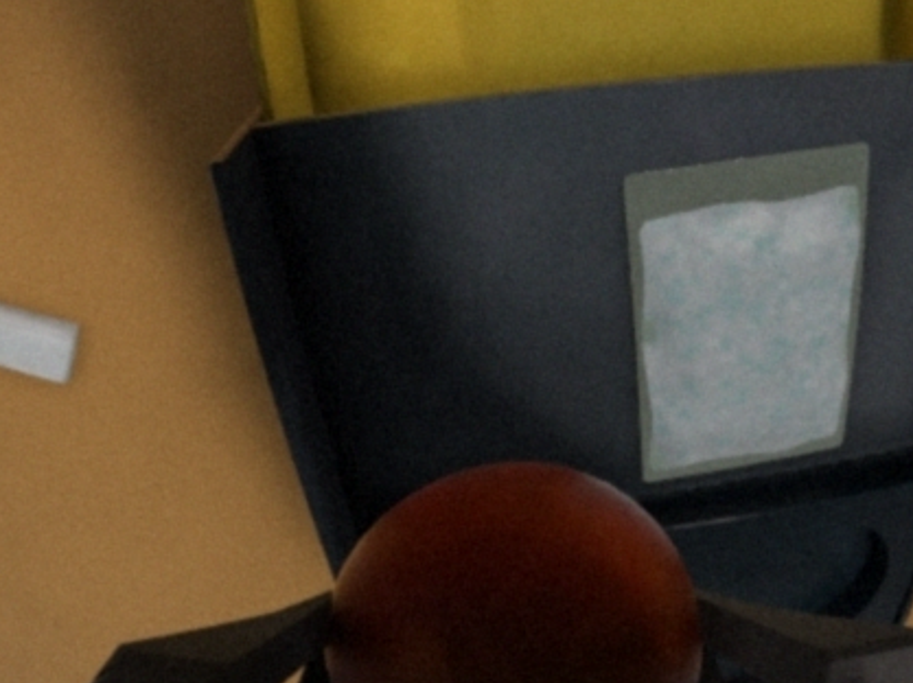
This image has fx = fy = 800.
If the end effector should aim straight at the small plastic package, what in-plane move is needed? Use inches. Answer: right 2.8 in / up 2.2 in
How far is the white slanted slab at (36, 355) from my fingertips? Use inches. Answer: 8.8 in
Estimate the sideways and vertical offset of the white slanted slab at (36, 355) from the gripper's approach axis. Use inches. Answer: left 7.3 in / up 1.1 in
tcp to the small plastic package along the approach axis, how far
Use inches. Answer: 1.8 in
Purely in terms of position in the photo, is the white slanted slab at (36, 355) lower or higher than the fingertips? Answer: higher
